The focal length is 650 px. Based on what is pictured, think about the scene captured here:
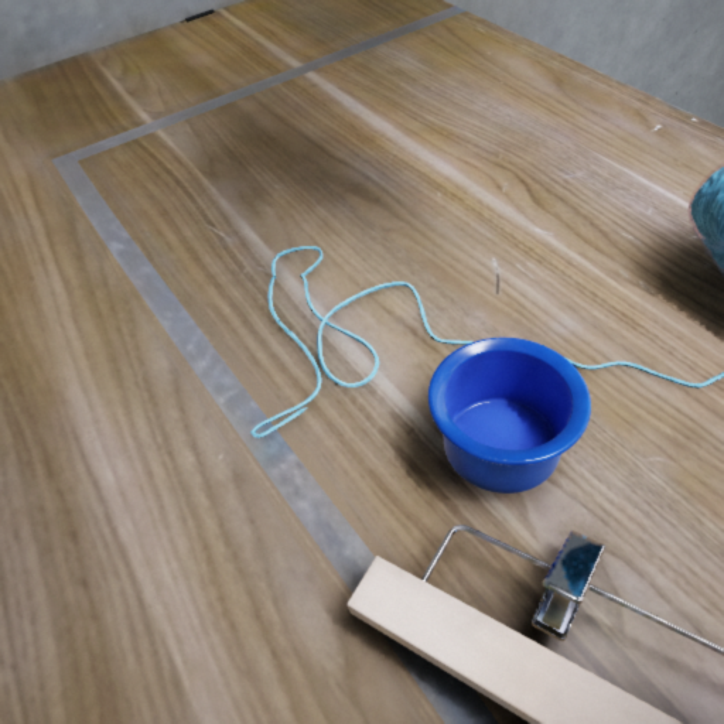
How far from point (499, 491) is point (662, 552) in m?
0.083

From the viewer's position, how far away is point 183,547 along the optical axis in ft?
1.132

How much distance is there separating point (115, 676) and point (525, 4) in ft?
3.768

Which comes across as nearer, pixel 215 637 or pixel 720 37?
pixel 215 637

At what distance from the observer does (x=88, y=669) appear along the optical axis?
12.14 inches

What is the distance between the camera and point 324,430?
0.387 meters

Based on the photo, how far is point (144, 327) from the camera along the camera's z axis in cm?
45.8

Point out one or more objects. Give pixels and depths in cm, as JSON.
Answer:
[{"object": "blue bowl", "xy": [519, 392], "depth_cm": 37.9}, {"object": "hanger", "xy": [436, 622], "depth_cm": 28.3}]

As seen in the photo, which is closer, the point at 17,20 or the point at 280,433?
the point at 280,433

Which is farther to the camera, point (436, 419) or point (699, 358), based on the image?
point (699, 358)

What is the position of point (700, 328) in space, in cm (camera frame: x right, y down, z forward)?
(21.5, -2.1, 41.4)

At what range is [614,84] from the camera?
2.042ft

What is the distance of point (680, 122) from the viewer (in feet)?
1.870

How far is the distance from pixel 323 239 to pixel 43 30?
1.616 feet

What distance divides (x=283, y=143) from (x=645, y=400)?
0.395 meters

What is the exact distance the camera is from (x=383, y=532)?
341 millimetres

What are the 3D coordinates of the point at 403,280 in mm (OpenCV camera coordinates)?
(30, -58, 467)

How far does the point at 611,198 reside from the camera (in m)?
0.508
